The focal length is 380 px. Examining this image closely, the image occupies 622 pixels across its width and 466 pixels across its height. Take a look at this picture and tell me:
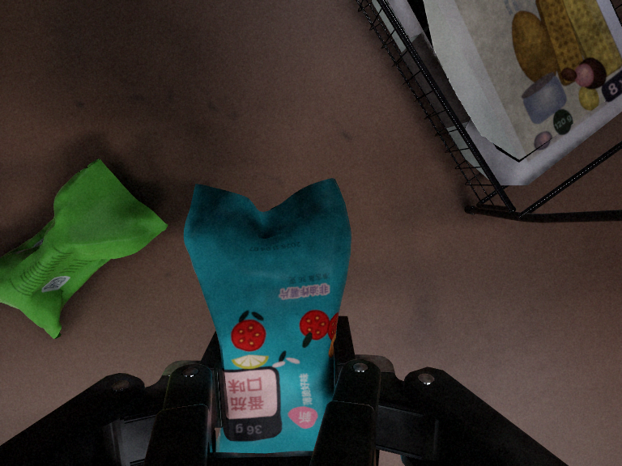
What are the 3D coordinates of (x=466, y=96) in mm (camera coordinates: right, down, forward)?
(81, -71, 200)

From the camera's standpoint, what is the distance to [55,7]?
0.235m

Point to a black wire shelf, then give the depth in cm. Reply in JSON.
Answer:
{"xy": [495, 209], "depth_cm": 23.2}

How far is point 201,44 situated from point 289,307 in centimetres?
19.6

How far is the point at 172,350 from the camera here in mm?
275

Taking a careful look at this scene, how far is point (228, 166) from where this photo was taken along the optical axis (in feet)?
0.842

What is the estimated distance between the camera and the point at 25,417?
27.6 centimetres

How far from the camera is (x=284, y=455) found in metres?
0.087

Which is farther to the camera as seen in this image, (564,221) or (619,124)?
(619,124)

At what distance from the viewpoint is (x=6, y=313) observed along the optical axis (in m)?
0.263

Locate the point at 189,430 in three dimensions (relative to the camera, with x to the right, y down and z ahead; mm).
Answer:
(-27, 44, 84)

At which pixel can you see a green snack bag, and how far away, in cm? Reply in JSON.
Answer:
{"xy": [80, 213], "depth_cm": 22.0}

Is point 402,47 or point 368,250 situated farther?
point 368,250

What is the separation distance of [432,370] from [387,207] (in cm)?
16.7

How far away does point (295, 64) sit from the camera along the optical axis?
0.816ft

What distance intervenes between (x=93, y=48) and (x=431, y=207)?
24.4cm

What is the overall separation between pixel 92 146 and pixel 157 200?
0.052 metres

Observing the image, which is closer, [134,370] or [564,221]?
[564,221]

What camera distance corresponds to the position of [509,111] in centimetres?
20.8
